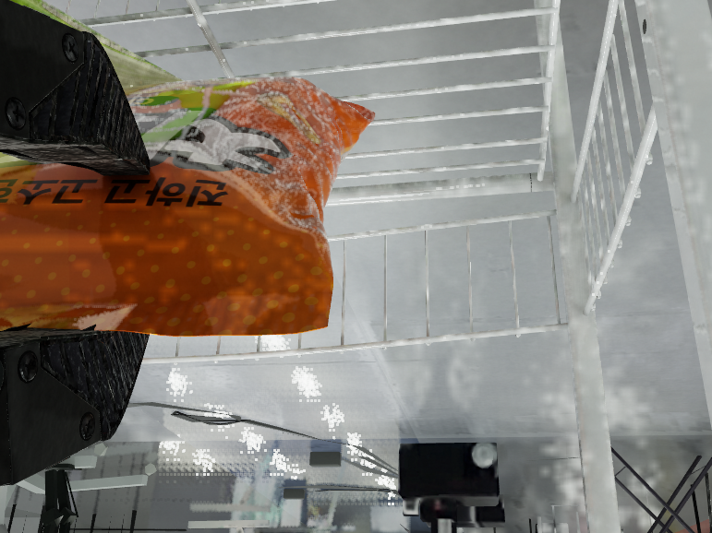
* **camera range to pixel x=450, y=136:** 1462 millimetres
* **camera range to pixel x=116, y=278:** 175 millimetres
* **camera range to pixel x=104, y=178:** 195 millimetres
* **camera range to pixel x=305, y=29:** 1205 millimetres
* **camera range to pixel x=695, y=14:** 183 millimetres
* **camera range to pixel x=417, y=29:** 1196 millimetres
